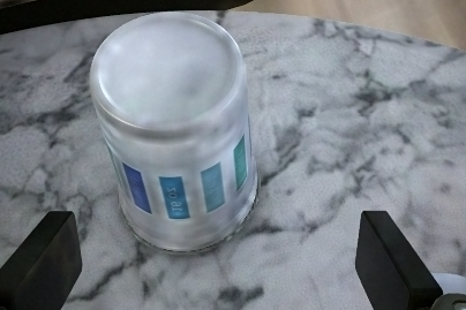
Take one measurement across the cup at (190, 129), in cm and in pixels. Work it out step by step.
Physical span ≈ 6.6 cm
Endpoints: (108, 150), (249, 115)
Span in the image = sqrt((249 - 108)^2 + (150 - 115)^2) = 145 px
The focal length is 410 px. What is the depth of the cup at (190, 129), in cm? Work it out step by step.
Depth = focal length * physical span / span in the image = 410 * 6.6 / 145 = 18.7 cm
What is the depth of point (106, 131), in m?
0.18
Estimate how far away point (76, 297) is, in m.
0.25
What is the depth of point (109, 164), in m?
0.29
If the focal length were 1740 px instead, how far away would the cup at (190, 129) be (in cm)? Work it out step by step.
Depth = focal length * physical span / span in the image = 1740 * 6.6 / 145 = 79.2 cm
